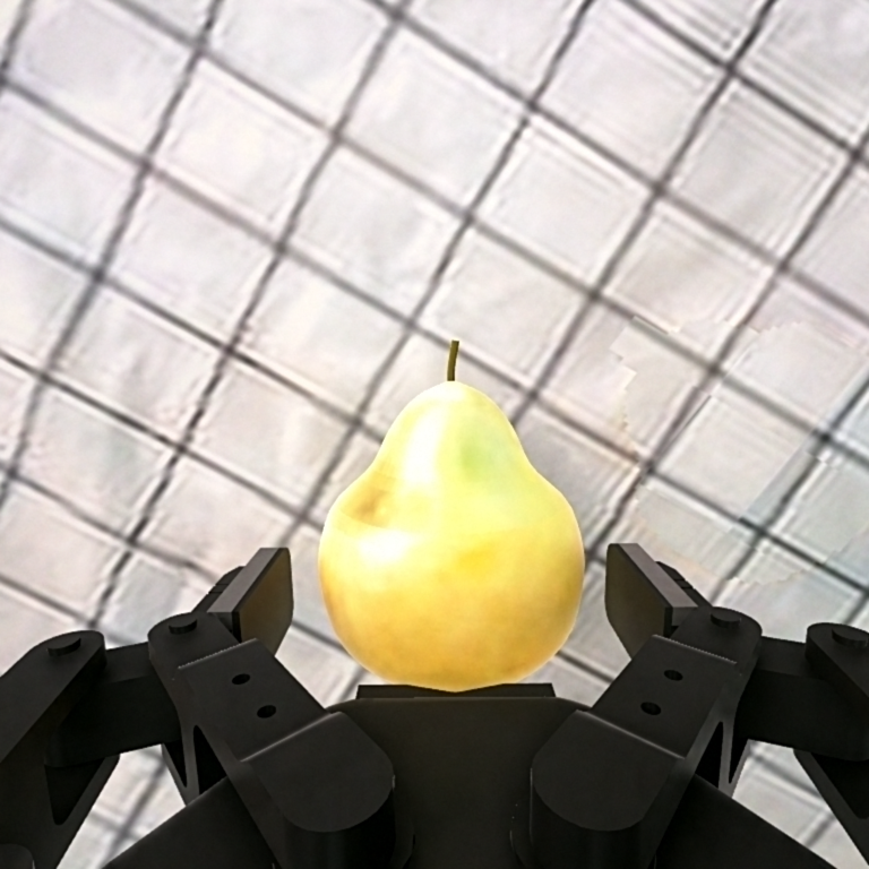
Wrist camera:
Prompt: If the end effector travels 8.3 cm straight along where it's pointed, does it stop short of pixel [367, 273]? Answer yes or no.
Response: No

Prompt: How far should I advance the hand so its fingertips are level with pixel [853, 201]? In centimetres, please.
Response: 4.1 cm

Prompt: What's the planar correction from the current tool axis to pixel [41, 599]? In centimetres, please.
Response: 14.8 cm to the left / 3.0 cm down

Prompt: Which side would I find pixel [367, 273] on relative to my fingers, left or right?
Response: Left

